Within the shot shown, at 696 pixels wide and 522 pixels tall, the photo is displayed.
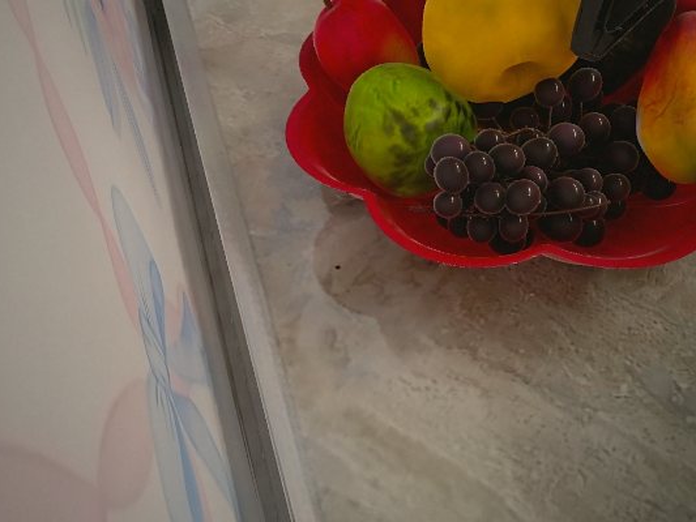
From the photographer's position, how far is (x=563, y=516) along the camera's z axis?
29.3cm

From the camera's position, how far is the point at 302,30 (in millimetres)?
521

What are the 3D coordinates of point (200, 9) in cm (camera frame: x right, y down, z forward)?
(-11.1, -18.9, 55.2)

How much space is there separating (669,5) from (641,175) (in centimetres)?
9.9

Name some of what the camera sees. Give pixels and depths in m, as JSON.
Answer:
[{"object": "dark purple grapes", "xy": [558, 168], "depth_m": 0.367}]

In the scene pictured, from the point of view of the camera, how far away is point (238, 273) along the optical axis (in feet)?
1.27

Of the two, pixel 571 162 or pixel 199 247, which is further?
pixel 199 247

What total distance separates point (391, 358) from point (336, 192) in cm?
11.4

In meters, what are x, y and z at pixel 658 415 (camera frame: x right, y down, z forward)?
(0.133, 0.066, 0.317)

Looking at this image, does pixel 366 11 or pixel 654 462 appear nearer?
pixel 654 462

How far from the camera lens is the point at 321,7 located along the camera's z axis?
538mm

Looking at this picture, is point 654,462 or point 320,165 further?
point 320,165

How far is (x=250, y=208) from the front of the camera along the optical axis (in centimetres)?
41.6

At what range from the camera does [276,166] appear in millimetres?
435

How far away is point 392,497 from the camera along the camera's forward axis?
30.4 centimetres

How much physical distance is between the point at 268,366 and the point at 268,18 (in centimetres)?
29.3

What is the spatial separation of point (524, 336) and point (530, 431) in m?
0.05

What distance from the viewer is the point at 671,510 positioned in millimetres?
291
